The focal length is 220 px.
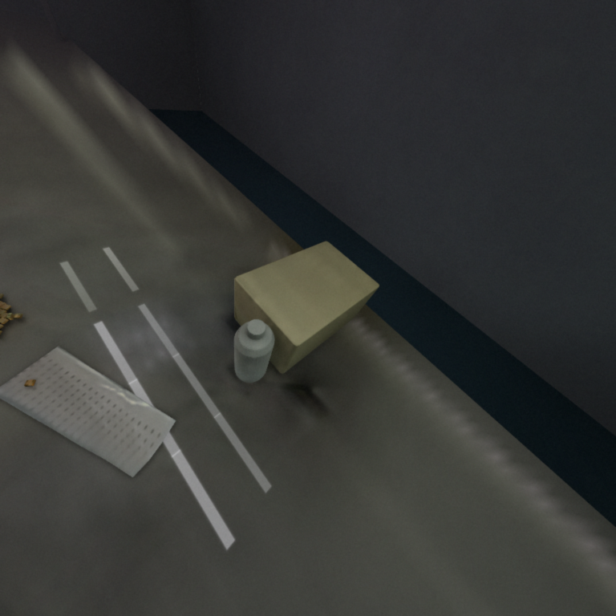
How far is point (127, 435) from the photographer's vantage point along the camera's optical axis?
1.298 feet

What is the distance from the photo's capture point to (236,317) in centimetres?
56.7

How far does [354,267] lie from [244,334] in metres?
0.348

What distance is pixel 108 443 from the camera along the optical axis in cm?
38.3

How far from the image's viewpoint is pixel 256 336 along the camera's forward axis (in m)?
0.366

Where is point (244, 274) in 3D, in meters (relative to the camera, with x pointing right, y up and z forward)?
(-0.137, 0.072, 0.471)

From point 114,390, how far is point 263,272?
1.230 feet

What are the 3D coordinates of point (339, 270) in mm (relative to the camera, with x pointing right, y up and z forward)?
(82, 96, 563)

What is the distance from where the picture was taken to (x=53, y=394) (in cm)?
40.2

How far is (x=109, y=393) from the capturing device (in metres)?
0.424

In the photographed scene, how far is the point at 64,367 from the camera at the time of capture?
0.429m

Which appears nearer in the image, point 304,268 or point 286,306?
point 286,306

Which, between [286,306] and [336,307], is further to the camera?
[336,307]

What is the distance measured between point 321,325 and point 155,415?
0.366 meters

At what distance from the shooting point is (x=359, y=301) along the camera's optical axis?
520 mm

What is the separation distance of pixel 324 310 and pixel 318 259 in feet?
0.540
